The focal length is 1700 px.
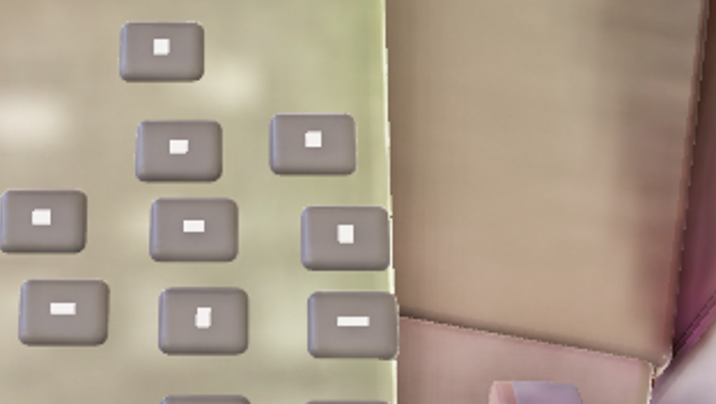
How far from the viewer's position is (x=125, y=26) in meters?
0.142

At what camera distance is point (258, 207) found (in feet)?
0.449

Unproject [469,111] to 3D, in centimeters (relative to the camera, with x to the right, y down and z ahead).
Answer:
(1.0, -0.9, 16.3)

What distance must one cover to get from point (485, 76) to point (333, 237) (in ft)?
0.117

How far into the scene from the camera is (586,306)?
15.6cm

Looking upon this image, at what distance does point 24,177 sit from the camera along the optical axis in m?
0.137

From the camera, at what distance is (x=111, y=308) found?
13.3 cm

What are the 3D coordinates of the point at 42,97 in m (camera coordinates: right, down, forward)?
(-0.026, -0.009, 0.140)

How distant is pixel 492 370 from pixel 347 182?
0.026m

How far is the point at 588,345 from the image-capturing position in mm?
155

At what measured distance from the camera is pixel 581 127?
0.163 m

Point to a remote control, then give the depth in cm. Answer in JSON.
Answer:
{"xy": [90, 363], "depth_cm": 13.1}

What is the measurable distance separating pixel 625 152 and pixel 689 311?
0.016 meters

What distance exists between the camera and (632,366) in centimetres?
15.5

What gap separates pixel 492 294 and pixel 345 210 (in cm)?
2.5
